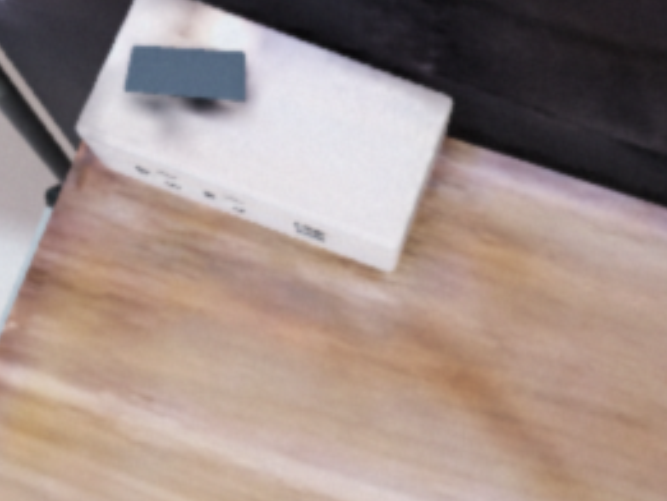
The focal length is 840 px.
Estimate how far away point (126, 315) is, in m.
0.376
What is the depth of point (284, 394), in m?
0.378
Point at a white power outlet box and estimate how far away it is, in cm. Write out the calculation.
Location: (361, 167)
Endpoints: (104, 66), (426, 188)
Size in the image = √((426 - 104)² + (188 - 66)²) = 344 px
Actual size ≈ 13.9 cm
Depth = focal length × actual size / size in the image = 840 × 13.9 / 344 = 33.9 cm
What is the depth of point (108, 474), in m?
0.367
